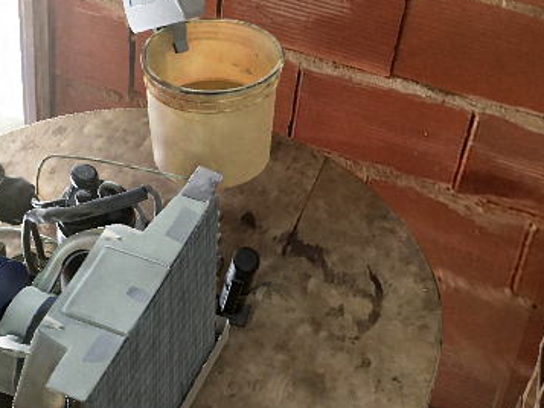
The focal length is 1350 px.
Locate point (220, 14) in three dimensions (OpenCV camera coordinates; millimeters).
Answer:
(-88, -324, 2313)

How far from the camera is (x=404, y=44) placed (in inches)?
88.08

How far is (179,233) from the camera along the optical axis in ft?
5.345

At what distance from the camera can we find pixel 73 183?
172.6 centimetres

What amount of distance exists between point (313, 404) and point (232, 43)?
1.894 ft

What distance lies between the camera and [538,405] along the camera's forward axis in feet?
7.635

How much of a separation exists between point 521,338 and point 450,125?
1.727ft

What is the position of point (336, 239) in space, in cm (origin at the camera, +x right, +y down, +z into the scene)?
(9.8, 5.5, 208.4)

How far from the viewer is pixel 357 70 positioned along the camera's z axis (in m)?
2.303

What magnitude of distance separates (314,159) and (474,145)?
0.304 meters

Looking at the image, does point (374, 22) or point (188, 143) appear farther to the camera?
point (374, 22)

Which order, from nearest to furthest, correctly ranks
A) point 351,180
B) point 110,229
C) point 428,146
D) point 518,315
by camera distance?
point 110,229
point 351,180
point 428,146
point 518,315

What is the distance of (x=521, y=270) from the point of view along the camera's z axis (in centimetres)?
249.9

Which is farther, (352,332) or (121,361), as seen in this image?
(352,332)

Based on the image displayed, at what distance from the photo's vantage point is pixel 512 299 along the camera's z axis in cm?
255.7

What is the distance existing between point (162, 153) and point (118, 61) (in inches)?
19.61

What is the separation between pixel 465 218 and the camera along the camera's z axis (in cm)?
245.7

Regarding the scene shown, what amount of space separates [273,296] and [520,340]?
80.6 centimetres

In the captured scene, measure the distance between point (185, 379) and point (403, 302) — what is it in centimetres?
38.4

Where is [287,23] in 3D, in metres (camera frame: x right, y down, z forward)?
(0.026, -0.304, 2.280)

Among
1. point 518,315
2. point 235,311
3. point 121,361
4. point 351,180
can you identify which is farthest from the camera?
point 518,315

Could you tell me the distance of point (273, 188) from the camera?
2159mm

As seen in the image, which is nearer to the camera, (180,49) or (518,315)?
(180,49)
